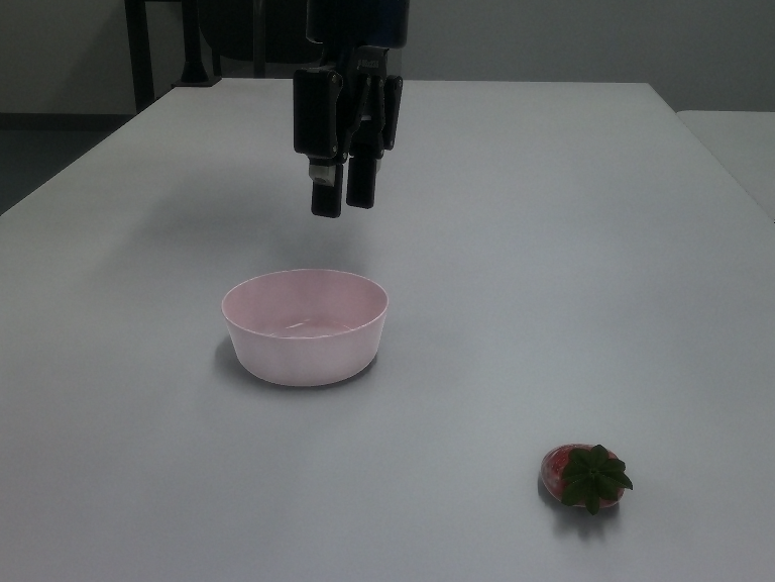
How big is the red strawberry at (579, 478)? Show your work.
Real size ≈ 4.2 cm
Edges: (551, 493), (618, 458)
Size in pixels = √((618 - 551)² + (493 - 458)²) = 76 px
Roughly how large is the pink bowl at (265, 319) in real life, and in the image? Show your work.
Real size ≈ 10.6 cm
Edges: (227, 327), (382, 327)
Size in pixels = 382 - 227 = 155 px
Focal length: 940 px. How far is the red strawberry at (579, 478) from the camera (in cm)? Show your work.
Depth = focal length · real size / size in pixels = 940 · 4.2 / 76 = 51.9 cm
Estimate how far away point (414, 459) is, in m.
0.57
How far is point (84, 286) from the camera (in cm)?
81.0
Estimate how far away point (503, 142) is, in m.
1.25
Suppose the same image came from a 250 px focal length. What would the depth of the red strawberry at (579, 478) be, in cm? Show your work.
Depth = focal length · real size / size in pixels = 250 · 4.2 / 76 = 13.8 cm
